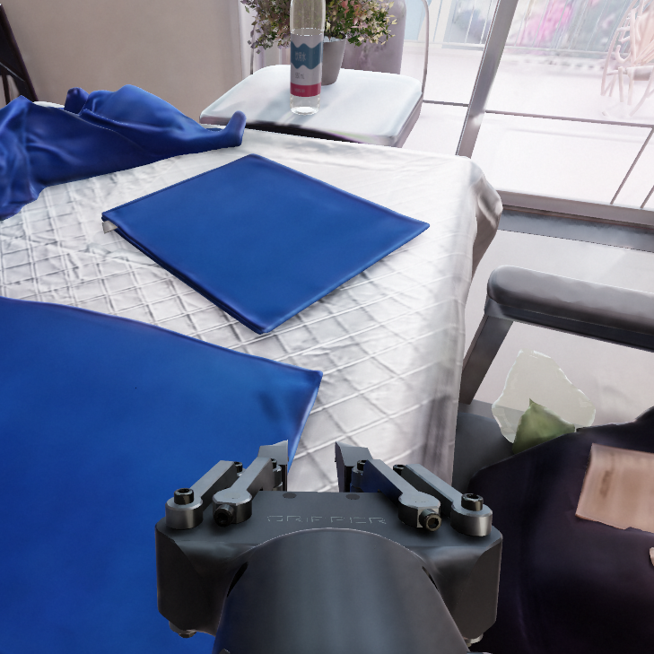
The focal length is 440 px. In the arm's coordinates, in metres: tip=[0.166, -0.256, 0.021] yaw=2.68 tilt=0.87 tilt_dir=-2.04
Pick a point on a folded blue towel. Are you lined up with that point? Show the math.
Folded blue towel: at (248, 223)
Where the gripper would land if it went straight down: (303, 532)
Error right in the image ≈ -0.068 m
Error up in the image ≈ 0.414 m
Image right, in the arm's axes = (cos(yaw), sin(yaw)) = (cos(2.68), sin(2.68)) = (-0.895, 0.445)
Image up, in the arm's axes = (-sin(yaw), cos(yaw)) = (-0.445, -0.895)
Move = error right × image right + error up × image up = -0.068 × (-0.895, 0.445) + 0.414 × (-0.445, -0.895) = (-0.123, -0.401) m
Target = tip + move = (0.166, -0.256) + (-0.123, -0.401) = (0.043, -0.657) m
Distance to move = √((-0.123)² + (-0.401)²) = 0.419 m
Lined up (within 0.02 m)? 0.419 ≥ 0.02, so no
